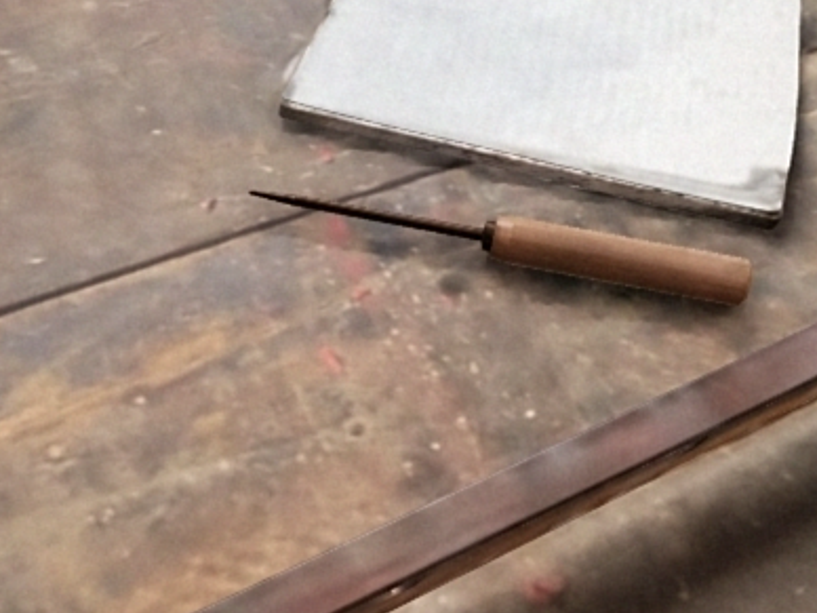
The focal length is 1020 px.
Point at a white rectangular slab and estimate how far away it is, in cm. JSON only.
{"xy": [493, 76], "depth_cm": 49.2}
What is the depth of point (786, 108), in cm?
49.1
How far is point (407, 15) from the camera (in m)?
0.51
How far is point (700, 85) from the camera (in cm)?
49.6
